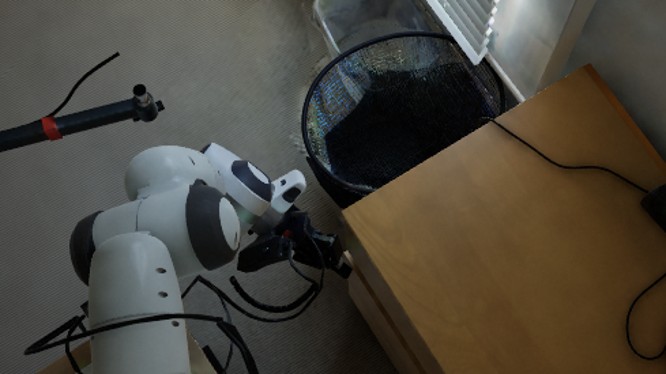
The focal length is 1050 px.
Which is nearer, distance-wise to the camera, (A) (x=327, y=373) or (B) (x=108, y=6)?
(A) (x=327, y=373)

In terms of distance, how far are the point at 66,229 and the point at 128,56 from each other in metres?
0.447

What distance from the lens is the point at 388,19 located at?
2.421m

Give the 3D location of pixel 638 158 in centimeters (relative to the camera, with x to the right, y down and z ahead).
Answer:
(48.4, -4.5, 165.2)

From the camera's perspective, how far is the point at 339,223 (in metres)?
2.417

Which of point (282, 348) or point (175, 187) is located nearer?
point (175, 187)

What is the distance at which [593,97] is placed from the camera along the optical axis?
66.27 inches

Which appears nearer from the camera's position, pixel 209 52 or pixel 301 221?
pixel 301 221

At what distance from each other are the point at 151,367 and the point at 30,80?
1.530m

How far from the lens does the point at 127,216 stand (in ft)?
4.314

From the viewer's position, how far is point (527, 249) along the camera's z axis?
161.5cm

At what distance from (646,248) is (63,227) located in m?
1.374

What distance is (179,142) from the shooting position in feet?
8.144

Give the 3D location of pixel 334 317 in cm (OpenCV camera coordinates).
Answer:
(0.3, 29.3, 235.6)

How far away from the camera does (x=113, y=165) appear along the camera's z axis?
247.0cm

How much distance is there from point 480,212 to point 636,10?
38.6 cm

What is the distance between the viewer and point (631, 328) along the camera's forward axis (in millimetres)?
1577
